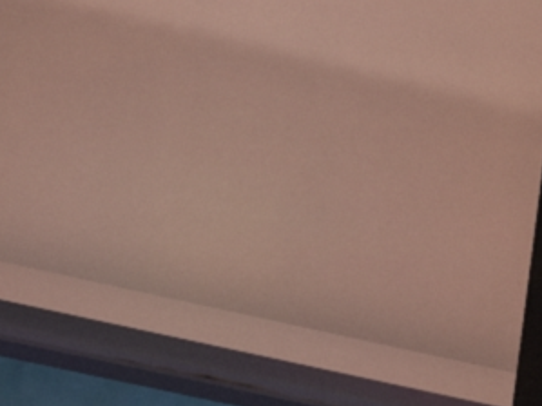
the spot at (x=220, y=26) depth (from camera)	0.13 meters
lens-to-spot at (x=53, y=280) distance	0.13 meters
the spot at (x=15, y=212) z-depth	0.13 meters
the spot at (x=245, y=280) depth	0.13 meters
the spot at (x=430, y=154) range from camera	0.13 meters
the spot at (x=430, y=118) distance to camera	0.13 meters
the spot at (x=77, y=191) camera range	0.13 meters
